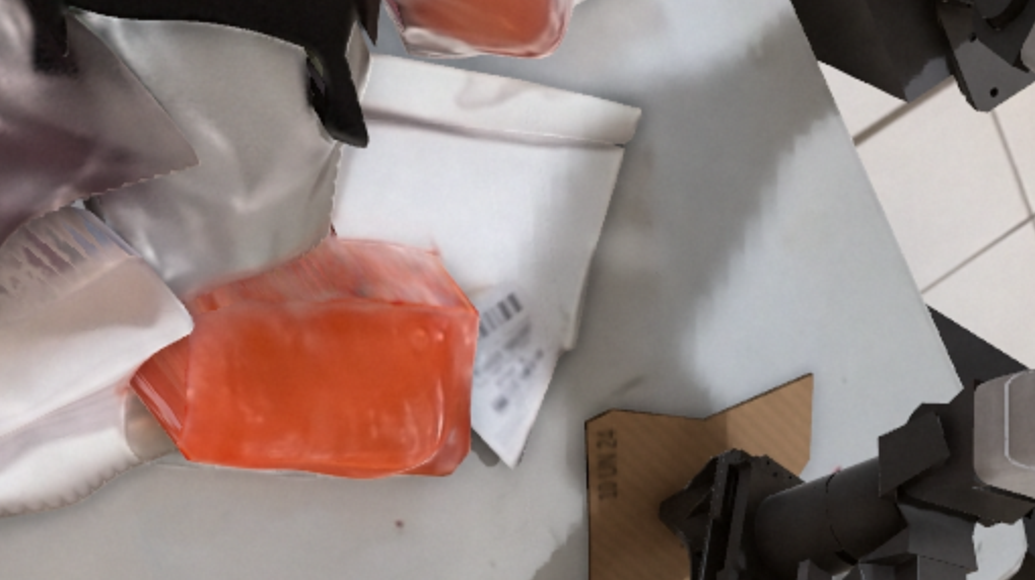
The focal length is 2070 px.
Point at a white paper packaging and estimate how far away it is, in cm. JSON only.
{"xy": [457, 175], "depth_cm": 115.5}
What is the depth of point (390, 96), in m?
1.117
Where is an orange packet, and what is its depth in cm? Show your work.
Location: (254, 359)
Opposite edges: (295, 470), (315, 249)
Size in pixels = √((315 − 295)² + (470 − 249)²) = 222 px
Actual size ≈ 12.2 cm
Depth = focal length × actual size / size in pixels = 2070 × 12.2 / 222 = 113.8 cm
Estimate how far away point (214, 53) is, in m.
1.038
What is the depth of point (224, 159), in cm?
104.6
